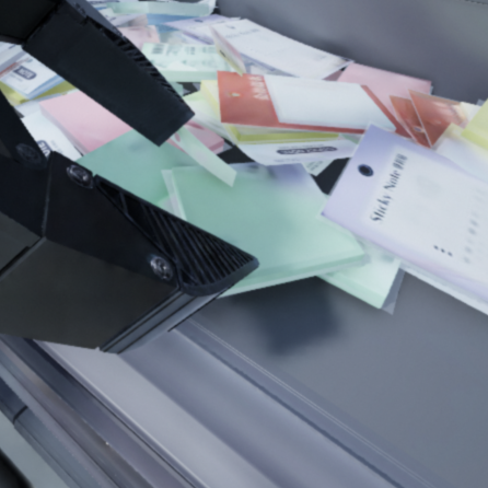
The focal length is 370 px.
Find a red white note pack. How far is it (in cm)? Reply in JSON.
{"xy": [350, 112], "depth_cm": 25.1}
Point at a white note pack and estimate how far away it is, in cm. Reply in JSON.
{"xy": [279, 55], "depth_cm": 34.1}
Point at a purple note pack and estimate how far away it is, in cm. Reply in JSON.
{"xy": [402, 224], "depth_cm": 18.4}
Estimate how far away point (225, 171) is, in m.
0.188
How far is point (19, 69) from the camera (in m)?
0.281
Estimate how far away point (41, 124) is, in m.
0.246
